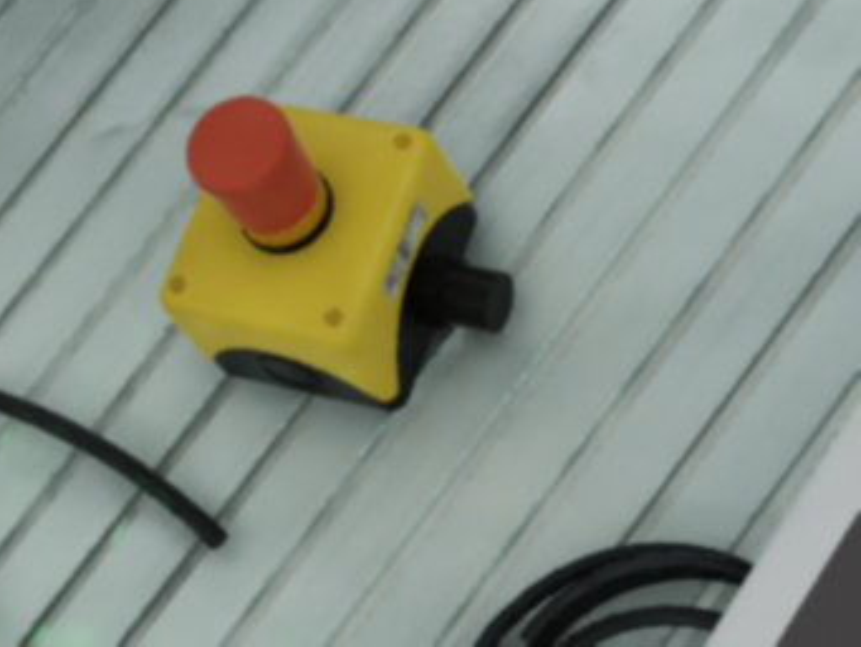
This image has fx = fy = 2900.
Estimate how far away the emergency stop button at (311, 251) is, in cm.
91.4
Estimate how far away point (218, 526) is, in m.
0.924
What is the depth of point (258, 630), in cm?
90.8
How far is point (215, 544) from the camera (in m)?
0.923
